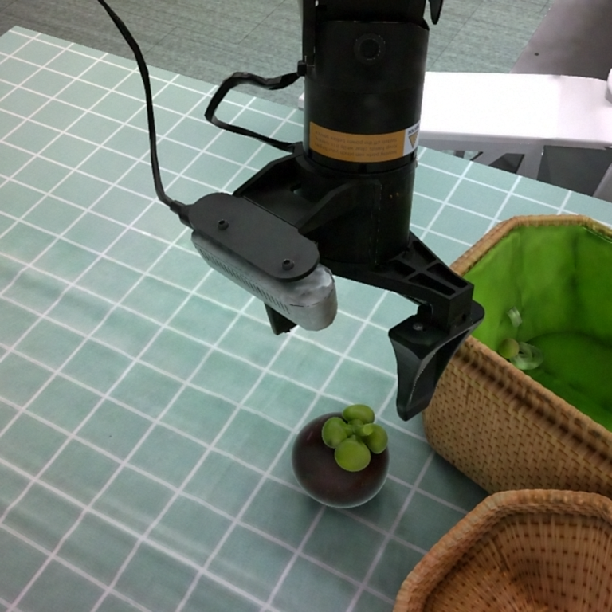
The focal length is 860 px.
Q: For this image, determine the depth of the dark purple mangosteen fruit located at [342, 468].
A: 537 millimeters.
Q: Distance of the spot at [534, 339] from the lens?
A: 626 millimeters.
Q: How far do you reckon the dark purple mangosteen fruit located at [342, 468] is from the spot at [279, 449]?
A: 81 millimeters.
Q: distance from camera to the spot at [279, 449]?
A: 607 millimeters.
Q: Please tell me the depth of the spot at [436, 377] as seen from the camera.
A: 473 millimeters.
